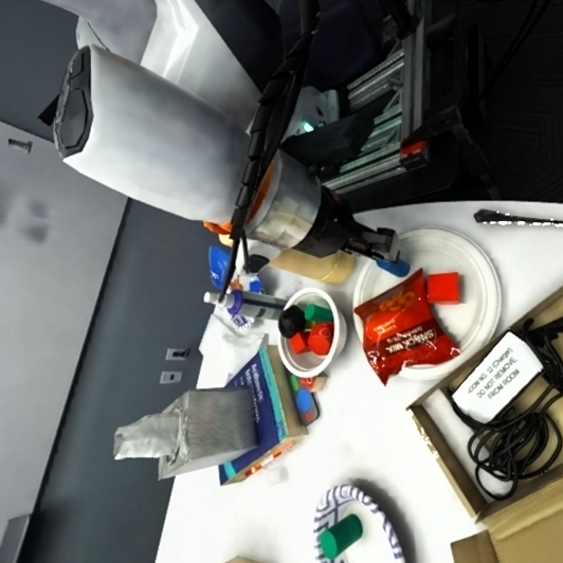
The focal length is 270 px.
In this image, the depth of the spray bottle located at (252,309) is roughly 54.8 cm.
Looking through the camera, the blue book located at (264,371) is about 58.4 cm away.
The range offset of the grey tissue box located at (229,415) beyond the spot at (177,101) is 36.2 cm.
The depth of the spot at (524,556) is 20.8 cm.
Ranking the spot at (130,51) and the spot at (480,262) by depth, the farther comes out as the spot at (130,51).
